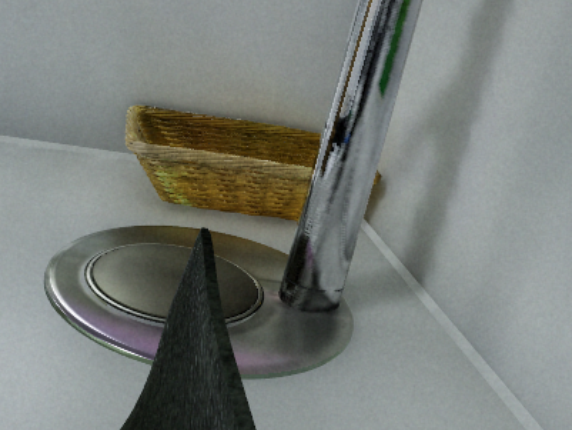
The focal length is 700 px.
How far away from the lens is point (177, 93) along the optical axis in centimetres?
75.7

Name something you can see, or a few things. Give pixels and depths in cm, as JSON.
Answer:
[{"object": "wicker basket", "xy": [206, 175], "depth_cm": 63.4}]

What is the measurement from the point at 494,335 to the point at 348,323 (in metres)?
0.098

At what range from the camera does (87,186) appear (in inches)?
25.83

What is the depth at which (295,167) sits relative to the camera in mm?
640

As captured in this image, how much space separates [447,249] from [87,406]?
0.311 meters

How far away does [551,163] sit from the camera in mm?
440

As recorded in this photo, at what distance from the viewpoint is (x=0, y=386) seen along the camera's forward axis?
35.0 cm

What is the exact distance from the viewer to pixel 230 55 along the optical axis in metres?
0.754

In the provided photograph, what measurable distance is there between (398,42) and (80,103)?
1.365 feet

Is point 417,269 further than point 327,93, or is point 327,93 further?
point 327,93

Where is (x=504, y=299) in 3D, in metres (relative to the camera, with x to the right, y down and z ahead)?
(0.145, 0.056, 0.470)

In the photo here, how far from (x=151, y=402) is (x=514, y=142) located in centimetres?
34.4

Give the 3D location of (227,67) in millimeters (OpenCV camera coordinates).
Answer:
(-64, -160, 758)

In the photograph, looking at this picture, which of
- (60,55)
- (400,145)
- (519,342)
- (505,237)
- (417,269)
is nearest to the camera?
(519,342)

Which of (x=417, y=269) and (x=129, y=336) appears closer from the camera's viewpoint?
(x=129, y=336)

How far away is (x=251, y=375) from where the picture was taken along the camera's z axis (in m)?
0.406

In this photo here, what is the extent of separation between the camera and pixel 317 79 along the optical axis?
784 mm
